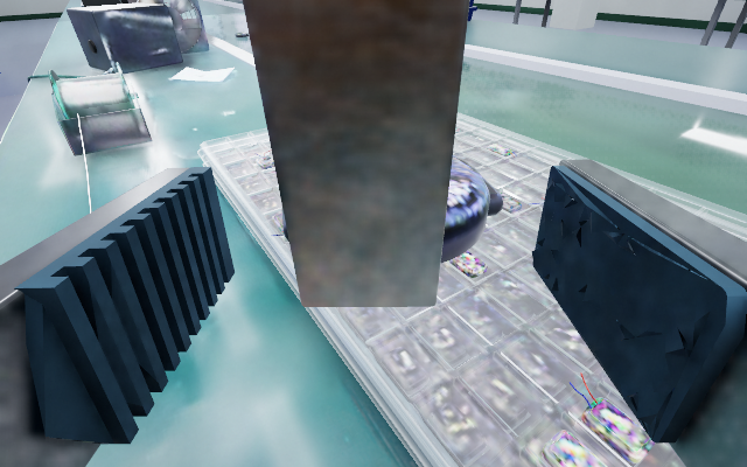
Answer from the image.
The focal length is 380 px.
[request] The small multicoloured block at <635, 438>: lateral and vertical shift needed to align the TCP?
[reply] That's 98 mm to the right and 102 mm down.
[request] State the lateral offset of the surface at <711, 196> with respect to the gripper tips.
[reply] Should be 326 mm to the right.
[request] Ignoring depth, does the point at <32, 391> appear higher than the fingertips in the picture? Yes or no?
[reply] No.
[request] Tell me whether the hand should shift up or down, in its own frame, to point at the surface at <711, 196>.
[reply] For pointing at the surface at <711, 196>, the required vertical shift in gripper coordinates is down.
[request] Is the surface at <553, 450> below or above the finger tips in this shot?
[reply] The surface at <553, 450> appears below the finger tips in the shot.
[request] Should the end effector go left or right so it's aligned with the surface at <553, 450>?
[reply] Right.
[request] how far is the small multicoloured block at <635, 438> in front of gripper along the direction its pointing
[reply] About 24 mm, forward only.
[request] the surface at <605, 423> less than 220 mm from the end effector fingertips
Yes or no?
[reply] yes
